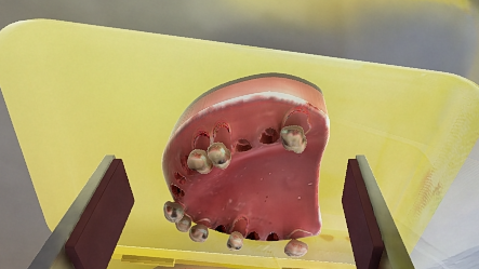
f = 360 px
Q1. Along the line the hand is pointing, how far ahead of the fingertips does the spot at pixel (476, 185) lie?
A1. 2.2 cm

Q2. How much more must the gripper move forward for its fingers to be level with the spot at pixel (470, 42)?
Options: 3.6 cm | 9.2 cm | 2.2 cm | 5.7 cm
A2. 2.2 cm

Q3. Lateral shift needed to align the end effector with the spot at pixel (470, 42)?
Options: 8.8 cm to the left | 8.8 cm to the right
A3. 8.8 cm to the right

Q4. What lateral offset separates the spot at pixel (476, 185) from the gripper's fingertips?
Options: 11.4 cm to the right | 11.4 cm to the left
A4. 11.4 cm to the right

